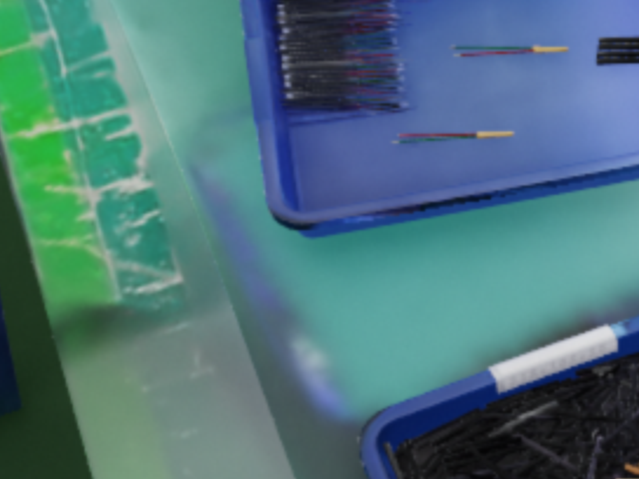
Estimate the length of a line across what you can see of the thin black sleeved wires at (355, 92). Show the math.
True size: about 5.9 cm
Edges: (279, 99), (410, 88)
Apparent size = sqrt((410 - 279)^2 + (99 - 88)^2) = 131 px
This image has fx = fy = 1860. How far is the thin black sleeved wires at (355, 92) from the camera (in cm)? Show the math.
Distance = focal length * true size / apparent size = 1860 * 5.9 / 131 = 83.8 cm
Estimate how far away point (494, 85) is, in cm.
82.9
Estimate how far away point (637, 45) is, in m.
0.830
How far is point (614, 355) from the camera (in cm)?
72.1
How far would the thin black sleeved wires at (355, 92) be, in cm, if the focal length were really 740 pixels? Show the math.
Distance = focal length * true size / apparent size = 740 * 5.9 / 131 = 33.3 cm
